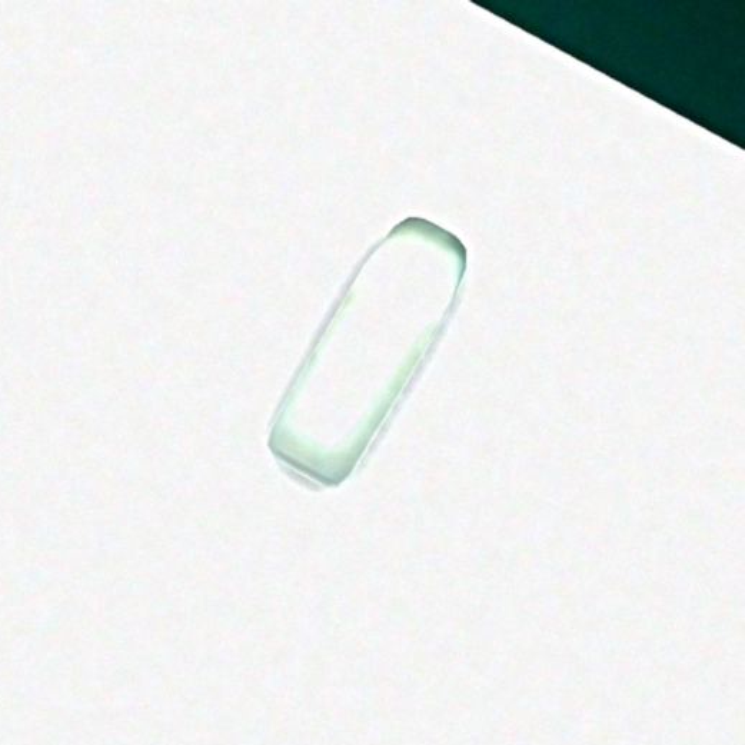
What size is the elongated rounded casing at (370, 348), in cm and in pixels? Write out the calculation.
True size ≈ 10.3 cm
Opposite edges: (298, 473), (441, 228)
Apparent size = √((441 − 298)² + (473 − 228)²) = 284 px
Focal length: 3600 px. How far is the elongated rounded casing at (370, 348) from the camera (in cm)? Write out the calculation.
Depth = focal length × true size / apparent size = 3600 × 10.3 / 284 = 130.6 cm
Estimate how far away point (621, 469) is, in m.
1.30
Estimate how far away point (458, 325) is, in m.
1.31
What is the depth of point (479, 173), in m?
1.32
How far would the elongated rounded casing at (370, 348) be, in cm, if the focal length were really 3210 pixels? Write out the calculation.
Depth = focal length × true size / apparent size = 3210 × 10.3 / 284 = 116.4 cm
